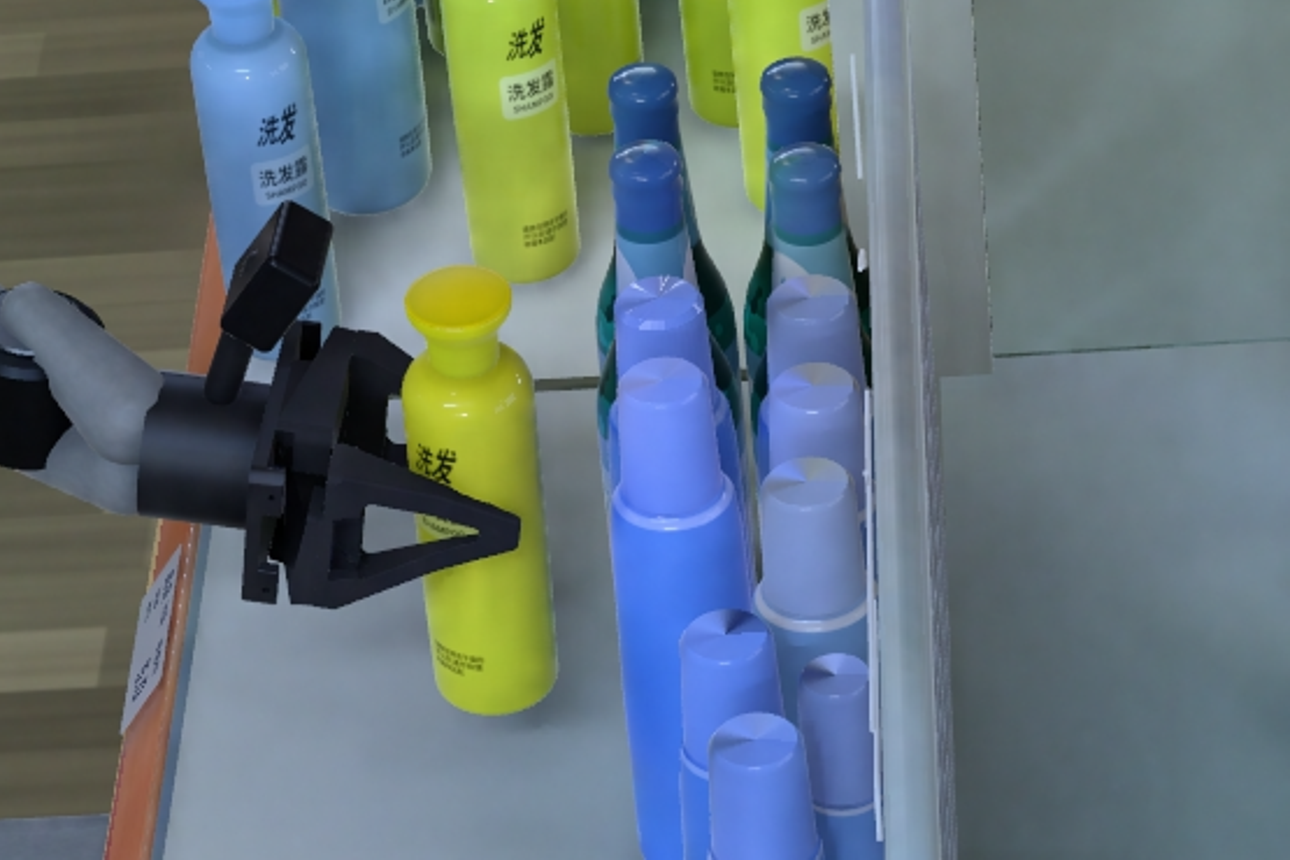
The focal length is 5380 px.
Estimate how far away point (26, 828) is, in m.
3.276
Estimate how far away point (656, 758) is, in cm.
202.3
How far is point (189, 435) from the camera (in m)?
2.038
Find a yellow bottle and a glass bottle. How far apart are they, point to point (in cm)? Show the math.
Yellow bottle: at (479, 428), depth ≈ 201.3 cm
Glass bottle: at (649, 245), depth ≈ 205.0 cm
Difference across the image ≈ 9.4 cm
Depth difference = 205.0 - 201.3 = 3.7 cm
Straight-line distance = sqrt(difference across the image^2 + depth difference^2) = sqrt(9.4^2 + 3.7^2) = 10.1 cm
